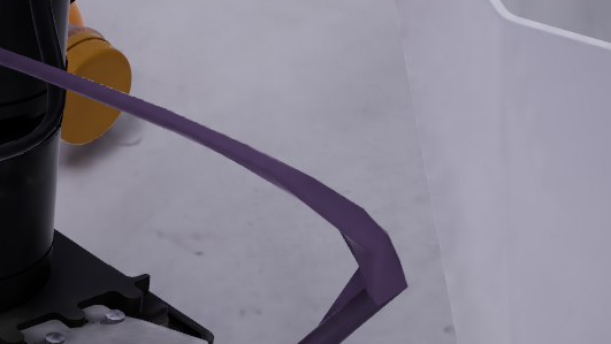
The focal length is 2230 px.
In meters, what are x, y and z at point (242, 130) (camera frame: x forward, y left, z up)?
(0.833, 0.024, 0.015)

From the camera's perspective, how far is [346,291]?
531 mm

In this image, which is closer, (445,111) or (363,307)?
(445,111)

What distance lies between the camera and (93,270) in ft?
1.982

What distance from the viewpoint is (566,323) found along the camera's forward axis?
18.49 inches

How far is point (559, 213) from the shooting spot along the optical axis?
0.444 meters

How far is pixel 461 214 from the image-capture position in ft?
1.660

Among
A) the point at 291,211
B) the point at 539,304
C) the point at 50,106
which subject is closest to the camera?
the point at 539,304

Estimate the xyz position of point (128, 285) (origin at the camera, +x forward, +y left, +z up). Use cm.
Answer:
(60.0, 4.8, -3.1)

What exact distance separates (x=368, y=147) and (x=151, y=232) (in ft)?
0.289

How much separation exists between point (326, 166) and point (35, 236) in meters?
0.250

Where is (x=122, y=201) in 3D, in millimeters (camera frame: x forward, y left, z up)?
(808, 66, -11)

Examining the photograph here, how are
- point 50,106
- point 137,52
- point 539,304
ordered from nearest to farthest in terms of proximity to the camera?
1. point 539,304
2. point 50,106
3. point 137,52

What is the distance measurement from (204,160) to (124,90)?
0.128ft

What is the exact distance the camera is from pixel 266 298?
2.517ft

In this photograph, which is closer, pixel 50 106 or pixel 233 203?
pixel 50 106

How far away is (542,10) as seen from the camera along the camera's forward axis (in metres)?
0.594

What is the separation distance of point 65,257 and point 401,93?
26.0 cm

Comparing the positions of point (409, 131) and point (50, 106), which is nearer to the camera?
point (50, 106)

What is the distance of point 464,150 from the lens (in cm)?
48.1

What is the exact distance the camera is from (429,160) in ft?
1.717

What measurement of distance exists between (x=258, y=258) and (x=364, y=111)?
85mm
